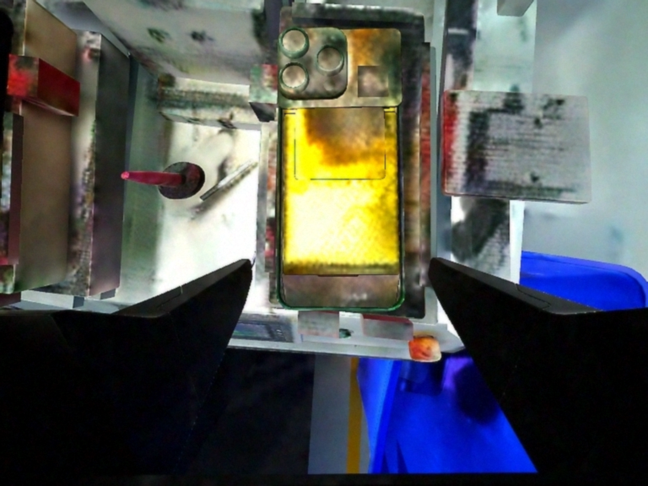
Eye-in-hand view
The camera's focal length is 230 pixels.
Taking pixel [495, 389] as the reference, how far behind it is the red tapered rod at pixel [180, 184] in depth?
12.2 centimeters farther.
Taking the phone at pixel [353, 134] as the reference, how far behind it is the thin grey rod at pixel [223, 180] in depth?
8.1 centimeters farther.
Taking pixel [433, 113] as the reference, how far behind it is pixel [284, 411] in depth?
23.6 centimeters farther.
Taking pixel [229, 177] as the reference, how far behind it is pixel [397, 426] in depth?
47.4 centimeters farther.
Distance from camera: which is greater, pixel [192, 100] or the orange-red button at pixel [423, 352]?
It's the orange-red button at pixel [423, 352].
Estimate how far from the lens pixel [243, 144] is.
Maybe 21.2 centimeters.
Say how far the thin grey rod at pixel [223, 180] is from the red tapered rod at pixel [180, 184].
3.4 centimeters or so.
